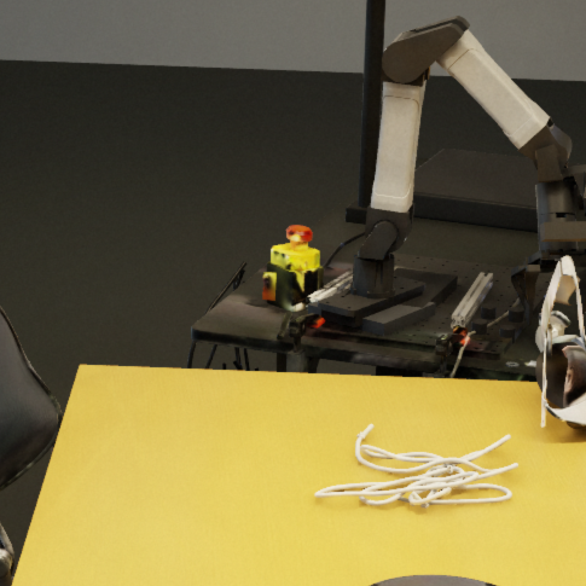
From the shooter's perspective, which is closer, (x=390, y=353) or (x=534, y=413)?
(x=534, y=413)

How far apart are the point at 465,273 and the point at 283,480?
95.7cm

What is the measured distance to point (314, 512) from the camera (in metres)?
3.051

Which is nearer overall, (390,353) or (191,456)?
(191,456)

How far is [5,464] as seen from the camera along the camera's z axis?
3.319m

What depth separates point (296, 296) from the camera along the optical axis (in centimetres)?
381.2

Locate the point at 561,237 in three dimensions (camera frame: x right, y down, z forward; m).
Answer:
(0.386, -0.080, 3.563)

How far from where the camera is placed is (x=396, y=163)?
144.93 inches

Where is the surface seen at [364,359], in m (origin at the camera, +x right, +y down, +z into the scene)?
(0.105, 0.098, 3.651)

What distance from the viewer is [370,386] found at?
3.514 metres

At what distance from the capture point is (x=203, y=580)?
284.2 cm

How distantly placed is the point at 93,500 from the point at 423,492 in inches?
16.40

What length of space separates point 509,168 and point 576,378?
128.9cm

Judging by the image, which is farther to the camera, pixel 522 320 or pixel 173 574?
pixel 522 320

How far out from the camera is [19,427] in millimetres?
3314

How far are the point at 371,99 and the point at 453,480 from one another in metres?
1.266

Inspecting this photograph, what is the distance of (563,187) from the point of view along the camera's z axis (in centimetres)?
364.6
